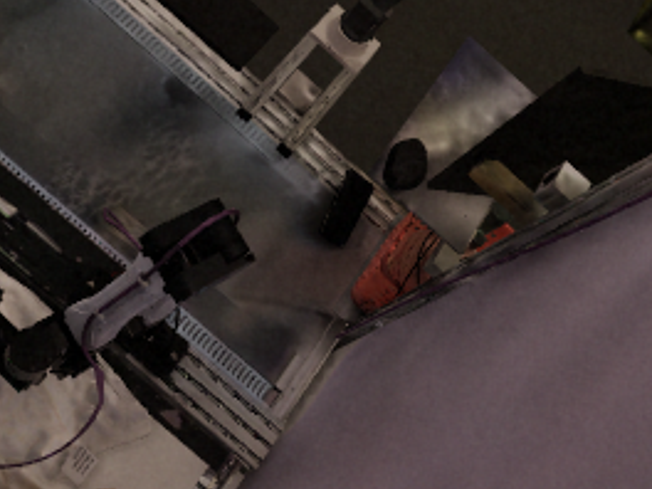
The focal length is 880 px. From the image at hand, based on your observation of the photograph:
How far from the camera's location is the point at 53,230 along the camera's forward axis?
1.393m

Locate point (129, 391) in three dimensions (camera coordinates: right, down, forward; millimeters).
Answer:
(-308, 231, 1363)

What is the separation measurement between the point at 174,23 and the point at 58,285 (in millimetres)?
578

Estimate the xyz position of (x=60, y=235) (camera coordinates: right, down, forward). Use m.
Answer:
(-0.431, -0.014, 1.396)

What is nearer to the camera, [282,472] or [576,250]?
[576,250]

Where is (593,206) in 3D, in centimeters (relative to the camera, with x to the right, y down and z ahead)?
(31.2, -4.5, 106.6)

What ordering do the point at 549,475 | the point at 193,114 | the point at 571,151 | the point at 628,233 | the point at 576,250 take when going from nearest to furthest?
the point at 549,475 → the point at 628,233 → the point at 576,250 → the point at 571,151 → the point at 193,114

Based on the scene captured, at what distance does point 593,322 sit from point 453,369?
24.0cm

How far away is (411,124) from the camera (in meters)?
1.342

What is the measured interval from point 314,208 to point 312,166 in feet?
0.304

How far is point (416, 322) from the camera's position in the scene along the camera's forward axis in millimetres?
1343

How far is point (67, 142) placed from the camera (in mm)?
1459

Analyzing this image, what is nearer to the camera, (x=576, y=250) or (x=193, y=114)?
(x=576, y=250)

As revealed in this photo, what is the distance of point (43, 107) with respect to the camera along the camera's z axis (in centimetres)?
146.0

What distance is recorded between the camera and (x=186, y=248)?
110.1cm

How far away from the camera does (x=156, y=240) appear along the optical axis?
3.331 feet

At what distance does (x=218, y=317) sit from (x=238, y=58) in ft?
1.687

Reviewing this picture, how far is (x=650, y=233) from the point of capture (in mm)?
925

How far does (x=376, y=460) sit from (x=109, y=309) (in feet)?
1.216

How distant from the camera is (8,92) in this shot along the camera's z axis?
1439mm

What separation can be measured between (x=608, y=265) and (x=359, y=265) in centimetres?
74.0

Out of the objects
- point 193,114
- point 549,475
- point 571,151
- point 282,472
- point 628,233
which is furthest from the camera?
point 193,114

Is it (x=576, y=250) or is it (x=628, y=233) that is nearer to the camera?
(x=628, y=233)
